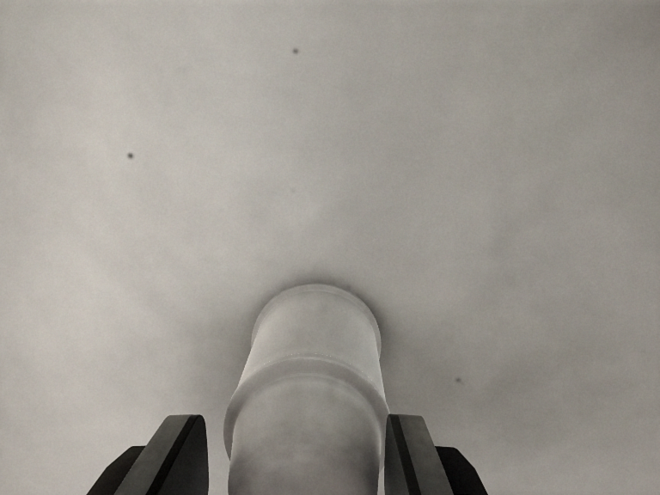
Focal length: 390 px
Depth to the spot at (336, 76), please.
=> The spot at (336, 76) sits about 0.123 m away.
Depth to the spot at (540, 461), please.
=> The spot at (540, 461) sits about 0.149 m away.
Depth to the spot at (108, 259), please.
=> The spot at (108, 259) sits about 0.135 m away.
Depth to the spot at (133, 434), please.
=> The spot at (133, 434) sits about 0.148 m away.
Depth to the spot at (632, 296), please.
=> The spot at (632, 296) sits about 0.136 m away.
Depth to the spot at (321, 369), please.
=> The spot at (321, 369) sits about 0.086 m away.
